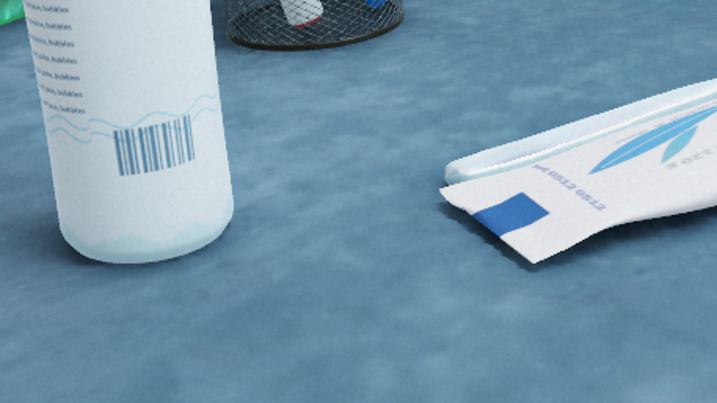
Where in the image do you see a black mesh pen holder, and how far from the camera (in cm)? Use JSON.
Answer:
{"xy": [325, 35], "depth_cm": 58.4}

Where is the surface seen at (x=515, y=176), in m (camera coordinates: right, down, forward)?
(0.047, -0.008, 0.413)

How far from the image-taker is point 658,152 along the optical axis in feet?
1.316

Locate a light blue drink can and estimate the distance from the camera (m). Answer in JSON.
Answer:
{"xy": [120, 203], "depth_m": 0.384}

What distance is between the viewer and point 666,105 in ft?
1.513

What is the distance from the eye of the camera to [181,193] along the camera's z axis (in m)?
0.388

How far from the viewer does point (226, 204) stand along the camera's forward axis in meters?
0.406

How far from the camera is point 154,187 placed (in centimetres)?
38.3

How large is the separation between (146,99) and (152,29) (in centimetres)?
2.0

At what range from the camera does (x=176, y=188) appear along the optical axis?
1.268ft

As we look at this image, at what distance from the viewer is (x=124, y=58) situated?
367 millimetres

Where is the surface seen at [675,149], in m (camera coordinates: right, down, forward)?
(0.091, -0.015, 0.400)

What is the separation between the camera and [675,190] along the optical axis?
0.387 m
